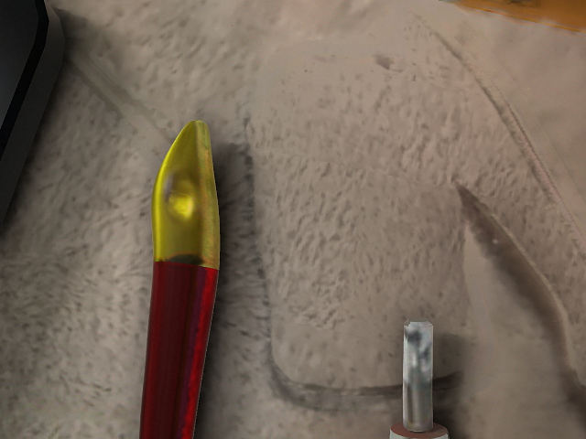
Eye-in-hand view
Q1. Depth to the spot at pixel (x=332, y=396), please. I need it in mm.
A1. about 180 mm

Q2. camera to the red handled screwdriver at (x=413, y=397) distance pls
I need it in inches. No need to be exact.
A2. about 7 in

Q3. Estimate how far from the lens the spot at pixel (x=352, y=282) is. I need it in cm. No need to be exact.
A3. about 18 cm

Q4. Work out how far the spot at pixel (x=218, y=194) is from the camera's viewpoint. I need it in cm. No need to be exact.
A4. about 18 cm

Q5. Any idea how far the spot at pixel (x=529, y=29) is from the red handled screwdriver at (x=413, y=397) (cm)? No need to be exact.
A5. about 12 cm

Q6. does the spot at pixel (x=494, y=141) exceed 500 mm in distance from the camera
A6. no

